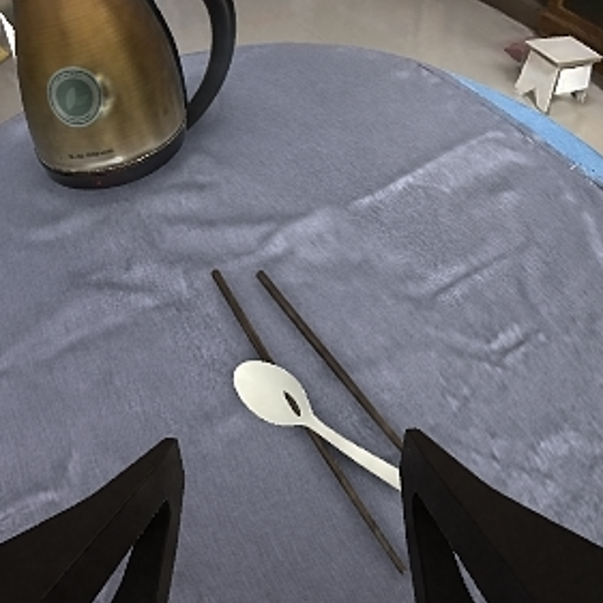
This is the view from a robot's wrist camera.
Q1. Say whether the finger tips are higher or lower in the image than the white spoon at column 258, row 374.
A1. In the image, the finger tips appear lower than the white spoon at column 258, row 374.

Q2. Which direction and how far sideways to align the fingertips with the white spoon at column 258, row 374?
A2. About 24 mm to the left.

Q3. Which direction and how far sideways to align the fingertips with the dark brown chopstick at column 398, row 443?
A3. About 62 mm to the right.

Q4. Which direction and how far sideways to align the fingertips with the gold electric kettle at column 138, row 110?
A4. About 137 mm to the left.

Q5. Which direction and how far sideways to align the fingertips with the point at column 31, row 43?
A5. About 221 mm to the left.

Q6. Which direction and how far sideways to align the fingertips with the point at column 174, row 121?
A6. About 115 mm to the left.

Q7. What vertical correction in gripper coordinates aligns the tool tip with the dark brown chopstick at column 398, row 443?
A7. You'd move 123 mm down.

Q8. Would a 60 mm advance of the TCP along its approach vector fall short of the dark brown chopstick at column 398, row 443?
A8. Yes.

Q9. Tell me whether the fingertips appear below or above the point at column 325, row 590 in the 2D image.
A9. In the 2D image, the fingertips are above the point at column 325, row 590.

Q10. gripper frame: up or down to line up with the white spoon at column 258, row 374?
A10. Shift down.

